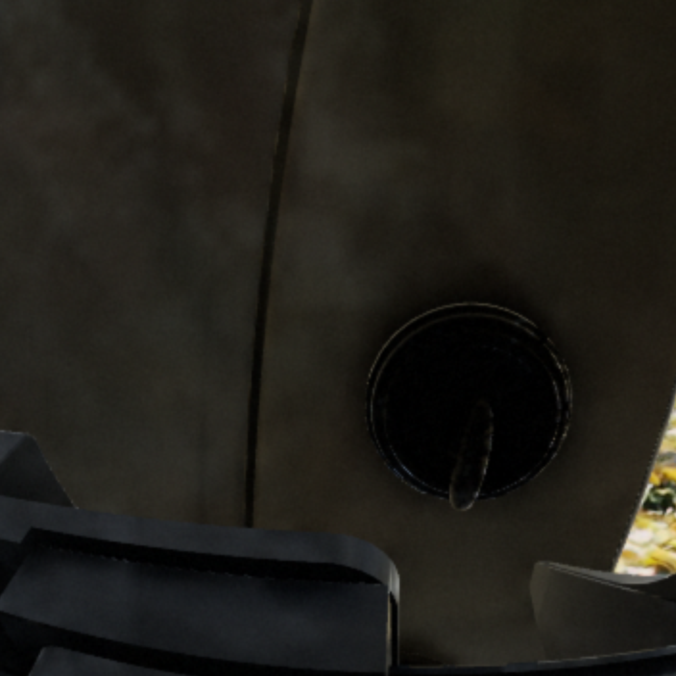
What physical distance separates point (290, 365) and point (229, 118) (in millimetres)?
77

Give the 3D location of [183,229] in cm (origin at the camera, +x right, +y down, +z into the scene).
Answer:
(-4.8, -3.3, 16.3)

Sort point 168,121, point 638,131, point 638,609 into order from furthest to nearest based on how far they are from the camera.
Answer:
point 168,121 → point 638,131 → point 638,609

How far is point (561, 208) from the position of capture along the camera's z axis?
0.474 feet

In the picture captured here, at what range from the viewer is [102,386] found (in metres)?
0.181

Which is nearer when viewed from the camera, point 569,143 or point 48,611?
point 48,611

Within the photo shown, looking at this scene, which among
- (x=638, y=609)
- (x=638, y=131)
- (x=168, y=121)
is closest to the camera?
(x=638, y=609)

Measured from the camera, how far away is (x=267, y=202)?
157 millimetres

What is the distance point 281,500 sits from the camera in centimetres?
18.2

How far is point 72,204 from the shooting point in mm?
167

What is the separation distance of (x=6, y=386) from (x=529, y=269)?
193 mm

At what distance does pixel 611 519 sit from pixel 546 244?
9.7 centimetres

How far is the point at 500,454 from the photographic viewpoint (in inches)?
6.08

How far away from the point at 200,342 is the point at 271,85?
0.266 feet

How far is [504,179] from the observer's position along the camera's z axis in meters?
0.145

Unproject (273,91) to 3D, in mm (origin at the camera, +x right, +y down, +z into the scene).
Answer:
(-20, -71, 149)

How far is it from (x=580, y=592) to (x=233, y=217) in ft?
0.444

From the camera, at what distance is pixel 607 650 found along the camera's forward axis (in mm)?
84

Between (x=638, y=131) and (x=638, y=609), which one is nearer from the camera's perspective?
(x=638, y=609)

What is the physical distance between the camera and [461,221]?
15.0 cm

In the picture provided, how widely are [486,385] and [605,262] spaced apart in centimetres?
5.1

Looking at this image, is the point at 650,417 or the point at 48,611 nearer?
the point at 48,611

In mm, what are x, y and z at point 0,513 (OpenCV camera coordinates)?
(-29, 15, 40)
